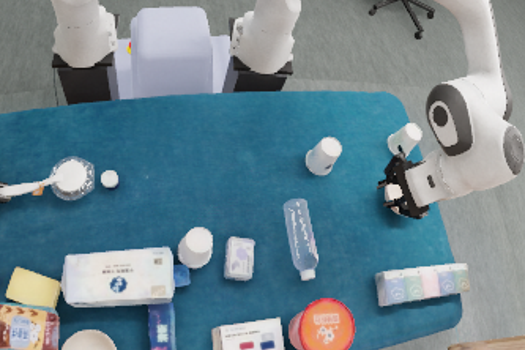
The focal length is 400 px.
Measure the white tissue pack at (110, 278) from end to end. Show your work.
True size ≈ 26.4 cm
Endpoints: (61, 281), (189, 274)
Size in the image = √((189 - 61)² + (281 - 274)²) = 128 px
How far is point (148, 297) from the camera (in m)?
0.735
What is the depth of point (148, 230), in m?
0.869
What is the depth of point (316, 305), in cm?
73.6
